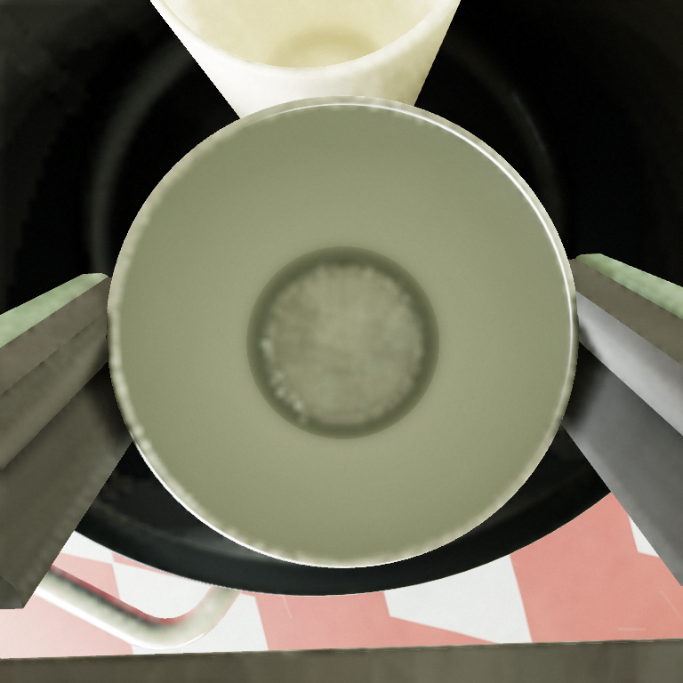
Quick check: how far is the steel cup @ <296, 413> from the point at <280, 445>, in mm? 26 millimetres
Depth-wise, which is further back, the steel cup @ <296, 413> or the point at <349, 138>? The steel cup @ <296, 413>
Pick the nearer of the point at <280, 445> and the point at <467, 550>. The point at <467, 550>
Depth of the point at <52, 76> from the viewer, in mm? 143 millimetres
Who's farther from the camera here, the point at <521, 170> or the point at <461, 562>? The point at <521, 170>
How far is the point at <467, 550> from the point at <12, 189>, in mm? 143 millimetres
